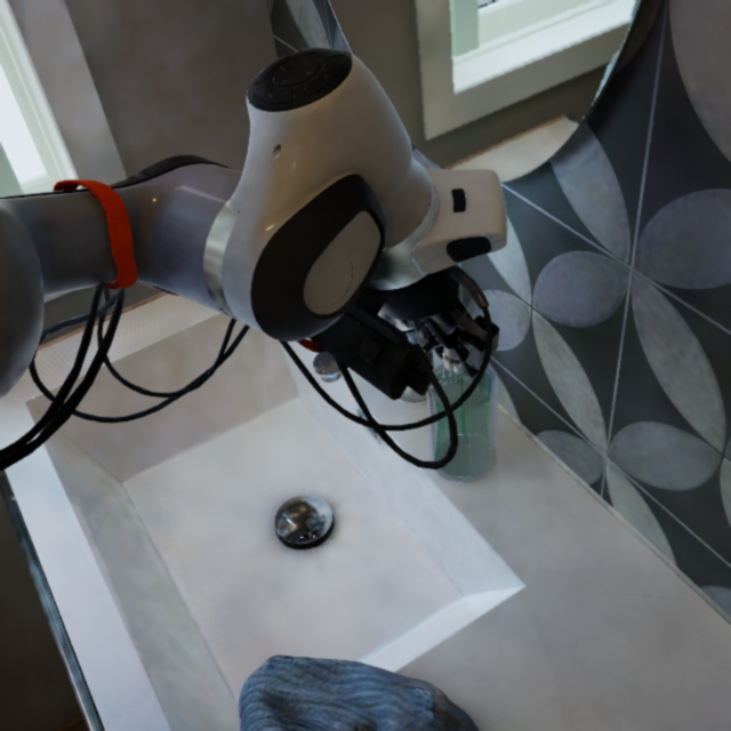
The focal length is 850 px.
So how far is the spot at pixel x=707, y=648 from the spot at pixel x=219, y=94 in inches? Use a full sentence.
As the crow flies, the spot at pixel x=707, y=648 to the spot at pixel x=219, y=94 is 32.0 inches.

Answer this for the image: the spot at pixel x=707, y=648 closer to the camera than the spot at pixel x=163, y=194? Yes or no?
no

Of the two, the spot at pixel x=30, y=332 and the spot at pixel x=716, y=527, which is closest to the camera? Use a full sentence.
Between the spot at pixel x=30, y=332 and the spot at pixel x=716, y=527, the one more in the foreground is the spot at pixel x=30, y=332.

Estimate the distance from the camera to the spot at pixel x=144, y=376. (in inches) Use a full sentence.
The spot at pixel x=144, y=376 sits 43.0 inches from the camera.

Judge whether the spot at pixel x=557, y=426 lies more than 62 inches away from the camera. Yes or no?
no

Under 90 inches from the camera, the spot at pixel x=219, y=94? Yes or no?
yes

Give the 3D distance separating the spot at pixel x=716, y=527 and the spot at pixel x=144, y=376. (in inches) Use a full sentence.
The straight-line distance between the spot at pixel x=716, y=527 and the spot at pixel x=144, y=376 is 27.9 inches.

